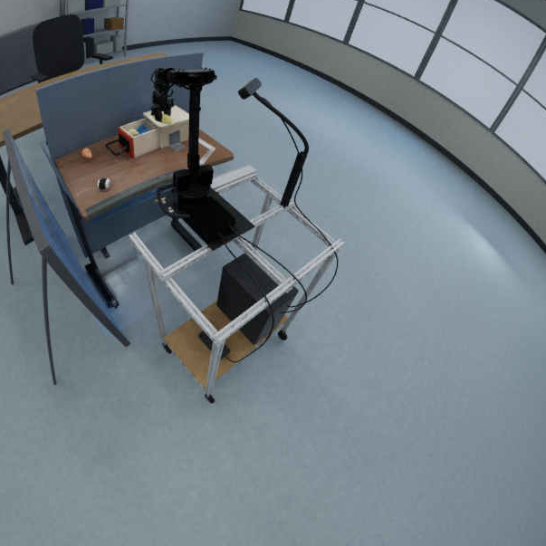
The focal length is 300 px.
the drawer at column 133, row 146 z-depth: 89.8 cm
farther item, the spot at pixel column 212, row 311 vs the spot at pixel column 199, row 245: the spot at pixel column 199, row 245
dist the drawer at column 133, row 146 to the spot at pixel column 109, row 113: 22.3 cm
